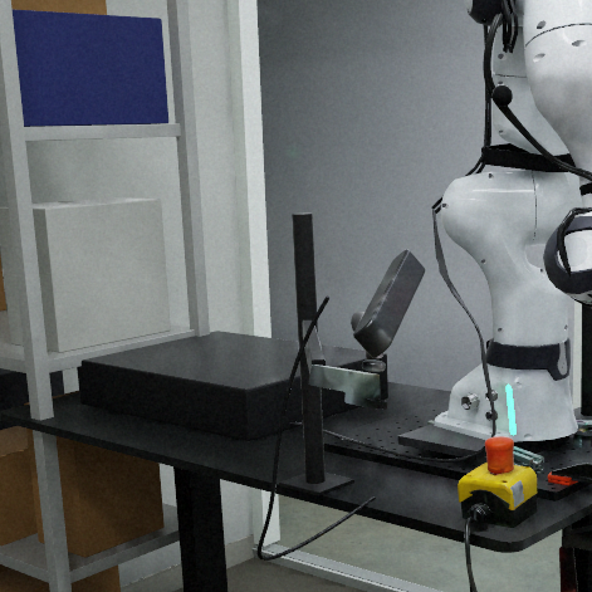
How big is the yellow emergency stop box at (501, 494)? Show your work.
Actual size: about 10.5 cm
Edge pixels: (457, 491), (536, 498)
Size in the image = sqrt((536 - 457)^2 + (498 - 491)^2) = 79 px
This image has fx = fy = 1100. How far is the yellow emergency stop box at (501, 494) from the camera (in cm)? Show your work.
Depth = focal length * actual size / size in the image = 1100 * 10.5 / 79 = 146.2 cm
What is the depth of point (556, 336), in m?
1.603
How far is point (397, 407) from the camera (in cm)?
201.8
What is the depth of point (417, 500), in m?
1.506
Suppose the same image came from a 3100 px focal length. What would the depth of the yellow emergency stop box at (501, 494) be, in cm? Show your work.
Depth = focal length * actual size / size in the image = 3100 * 10.5 / 79 = 412.0 cm
